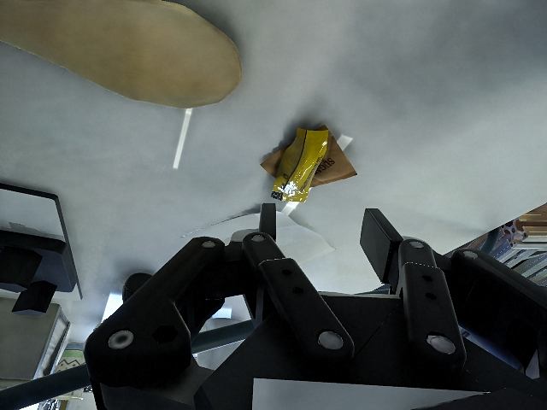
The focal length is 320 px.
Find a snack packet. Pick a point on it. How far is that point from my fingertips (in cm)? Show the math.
Where the fingertips would meet: at (317, 219), depth ≈ 17.4 cm
Snack packet: at (302, 174), depth ≈ 21.9 cm
Ahead = object depth - fingertip depth = 21.9 - 17.4 = 4.5 cm
Right of the fingertips ≈ -0.4 cm
Down from the fingertips ≈ -2.8 cm
Total distance = √(ahead² + right² + down²) = √(4.5² + (-0.4)² + (-2.8)²) = 5.3 cm
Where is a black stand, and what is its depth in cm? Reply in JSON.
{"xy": [32, 272], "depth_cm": 32.1}
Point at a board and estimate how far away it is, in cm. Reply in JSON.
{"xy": [32, 216], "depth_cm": 29.4}
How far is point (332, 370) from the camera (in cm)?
6.9
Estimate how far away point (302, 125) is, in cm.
20.8
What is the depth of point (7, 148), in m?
0.229
